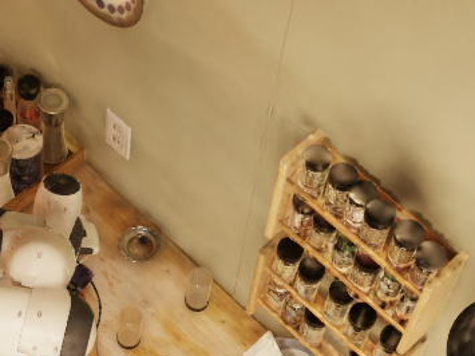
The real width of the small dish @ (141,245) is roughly 0.3ft.
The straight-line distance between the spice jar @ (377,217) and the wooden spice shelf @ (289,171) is 0.6ft.
